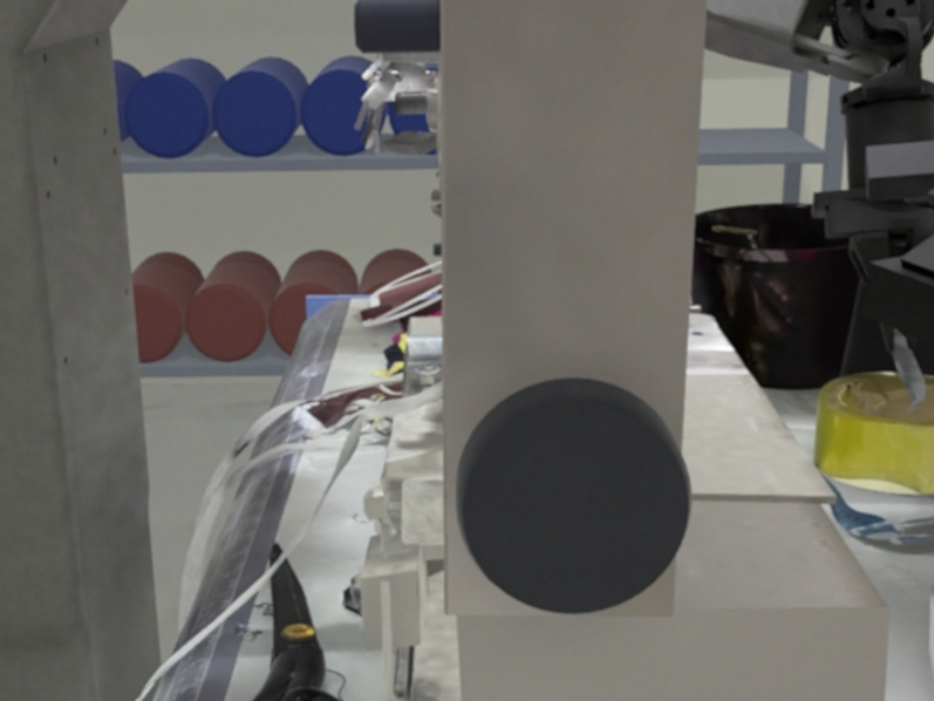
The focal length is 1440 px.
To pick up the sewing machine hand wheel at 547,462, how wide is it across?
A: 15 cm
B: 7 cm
B
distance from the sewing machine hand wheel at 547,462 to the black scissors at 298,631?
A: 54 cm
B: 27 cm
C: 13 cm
B
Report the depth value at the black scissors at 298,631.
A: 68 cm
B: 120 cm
A
